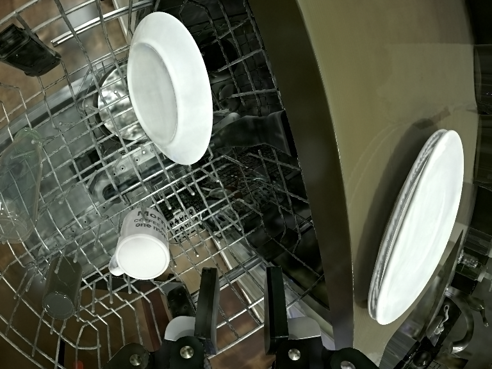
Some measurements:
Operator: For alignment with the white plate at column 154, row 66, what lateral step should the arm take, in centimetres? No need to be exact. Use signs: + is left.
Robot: 10
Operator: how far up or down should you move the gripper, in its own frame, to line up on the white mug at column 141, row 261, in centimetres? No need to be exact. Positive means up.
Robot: -16
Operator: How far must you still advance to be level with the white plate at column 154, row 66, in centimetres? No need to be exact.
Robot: 19
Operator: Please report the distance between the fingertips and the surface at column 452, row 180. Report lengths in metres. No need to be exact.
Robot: 0.26
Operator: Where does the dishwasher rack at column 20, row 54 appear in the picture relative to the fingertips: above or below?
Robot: above
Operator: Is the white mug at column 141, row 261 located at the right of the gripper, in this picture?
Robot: nope
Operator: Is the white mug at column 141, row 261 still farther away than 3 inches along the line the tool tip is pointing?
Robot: yep
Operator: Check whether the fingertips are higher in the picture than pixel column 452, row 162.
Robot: nope
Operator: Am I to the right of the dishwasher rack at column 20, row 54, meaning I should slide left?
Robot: yep
